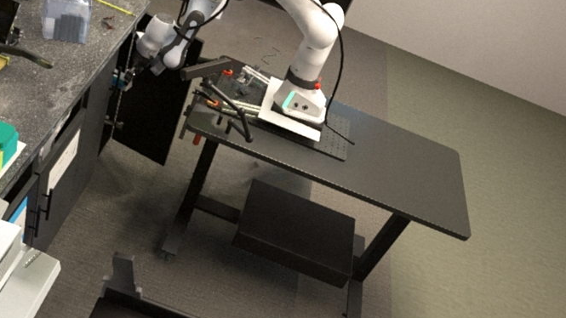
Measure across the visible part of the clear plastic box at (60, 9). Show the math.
Real size ≈ 16.9 cm
Opposite edges: (42, 7), (90, 14)
Size in pixels = √((90 − 42)² + (14 − 7)²) = 49 px
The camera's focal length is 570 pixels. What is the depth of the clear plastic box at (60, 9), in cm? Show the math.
Distance from the camera = focal length × real size ÷ size in pixels = 570 × 16.9 ÷ 49 = 196.6 cm
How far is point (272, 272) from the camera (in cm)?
279.0
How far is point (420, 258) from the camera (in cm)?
320.7
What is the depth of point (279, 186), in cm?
326.0
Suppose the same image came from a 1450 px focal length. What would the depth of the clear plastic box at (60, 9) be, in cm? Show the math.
Distance from the camera = focal length × real size ÷ size in pixels = 1450 × 16.9 ÷ 49 = 500.1 cm
